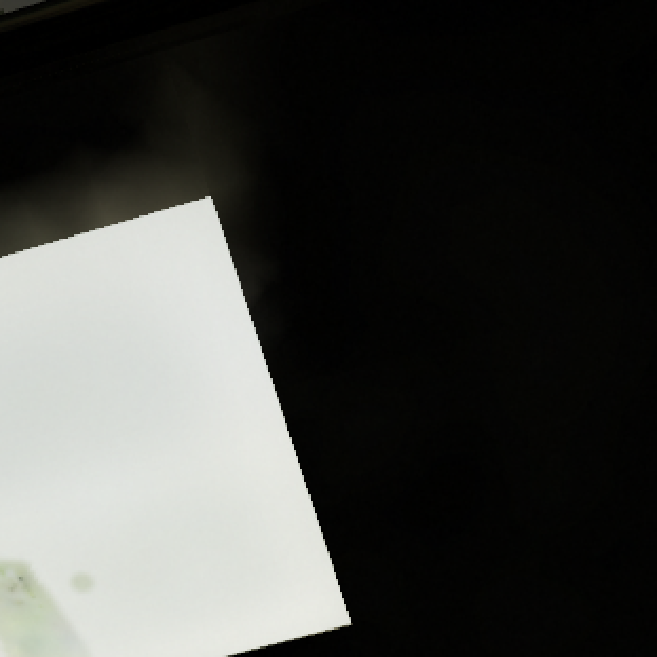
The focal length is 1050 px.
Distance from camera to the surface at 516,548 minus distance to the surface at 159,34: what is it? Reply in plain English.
From the camera, the surface at 516,548 is more distant than the surface at 159,34 by 1.2 feet.
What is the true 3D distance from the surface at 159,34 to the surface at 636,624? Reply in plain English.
The segment joining the surface at 159,34 and the surface at 636,624 has a length of 4.8 feet.
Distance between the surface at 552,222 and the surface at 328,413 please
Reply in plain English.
The distance separating the surface at 552,222 and the surface at 328,413 is roughly 1.7 feet.
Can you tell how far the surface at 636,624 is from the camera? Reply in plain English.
In this image, the depth of the surface at 636,624 is roughly 7.0 feet.
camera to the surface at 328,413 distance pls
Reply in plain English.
The depth of the surface at 328,413 is 6.3 feet.
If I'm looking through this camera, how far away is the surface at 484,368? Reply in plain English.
The depth of the surface at 484,368 is 6.3 feet.
